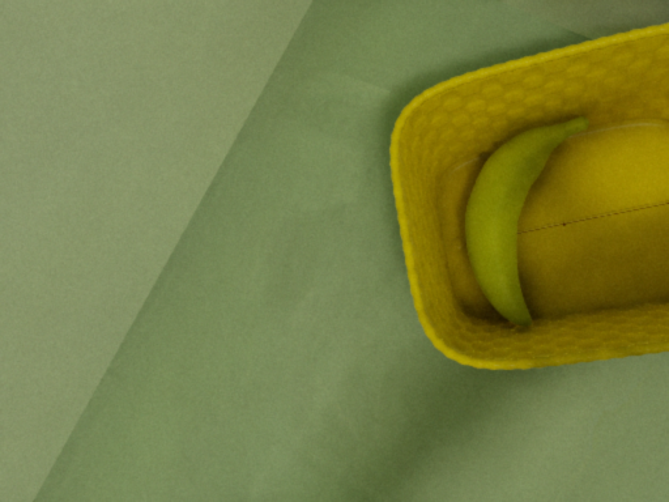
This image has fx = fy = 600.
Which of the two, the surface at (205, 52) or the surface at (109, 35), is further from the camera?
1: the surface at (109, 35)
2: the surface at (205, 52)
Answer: 2
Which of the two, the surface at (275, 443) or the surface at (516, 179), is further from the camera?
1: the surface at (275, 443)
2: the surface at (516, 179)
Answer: 1
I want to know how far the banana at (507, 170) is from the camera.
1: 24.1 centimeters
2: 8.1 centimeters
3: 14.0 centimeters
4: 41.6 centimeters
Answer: 4
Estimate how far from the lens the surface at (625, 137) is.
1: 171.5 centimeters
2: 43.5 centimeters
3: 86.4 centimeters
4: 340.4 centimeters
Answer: 2
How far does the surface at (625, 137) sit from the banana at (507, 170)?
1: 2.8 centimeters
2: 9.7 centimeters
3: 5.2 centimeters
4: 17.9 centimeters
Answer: 2
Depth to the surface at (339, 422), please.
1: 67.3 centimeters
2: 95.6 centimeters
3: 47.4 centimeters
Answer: 3
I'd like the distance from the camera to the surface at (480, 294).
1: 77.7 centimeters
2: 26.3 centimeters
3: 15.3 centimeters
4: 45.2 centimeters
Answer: 4
